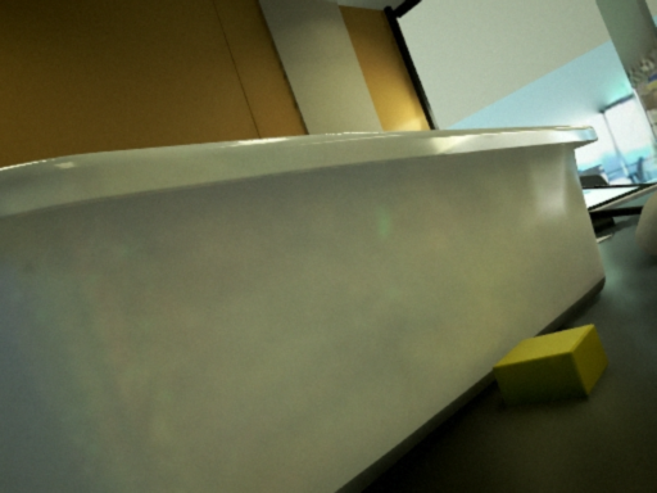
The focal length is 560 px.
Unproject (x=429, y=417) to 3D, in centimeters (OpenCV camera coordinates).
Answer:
(3.2, 5.5, 17.8)

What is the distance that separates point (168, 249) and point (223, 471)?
0.161 feet

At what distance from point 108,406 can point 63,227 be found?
0.036 meters

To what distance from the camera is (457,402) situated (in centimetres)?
19.2

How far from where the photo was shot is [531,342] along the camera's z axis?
0.683 ft

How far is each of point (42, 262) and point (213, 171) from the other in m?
0.038

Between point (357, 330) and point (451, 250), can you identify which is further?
point (451, 250)

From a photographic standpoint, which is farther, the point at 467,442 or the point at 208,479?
the point at 467,442

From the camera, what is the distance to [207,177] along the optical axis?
0.116m

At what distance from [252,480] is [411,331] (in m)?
0.072

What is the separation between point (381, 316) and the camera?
165 millimetres

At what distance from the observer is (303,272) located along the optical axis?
146 mm

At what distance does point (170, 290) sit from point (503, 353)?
14.9 cm

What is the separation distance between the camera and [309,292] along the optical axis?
0.146 meters

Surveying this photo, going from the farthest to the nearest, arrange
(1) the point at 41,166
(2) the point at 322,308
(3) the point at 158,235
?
(2) the point at 322,308 → (3) the point at 158,235 → (1) the point at 41,166

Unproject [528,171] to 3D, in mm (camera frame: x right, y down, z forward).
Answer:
(98, -37, 272)

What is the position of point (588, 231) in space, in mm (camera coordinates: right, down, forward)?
(151, -9, 323)

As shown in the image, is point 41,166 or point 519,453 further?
point 519,453

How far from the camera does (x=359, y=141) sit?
0.505 feet

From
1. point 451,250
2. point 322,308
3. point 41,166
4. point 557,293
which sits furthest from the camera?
point 557,293

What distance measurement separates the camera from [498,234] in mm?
236

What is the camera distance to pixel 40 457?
12.1cm
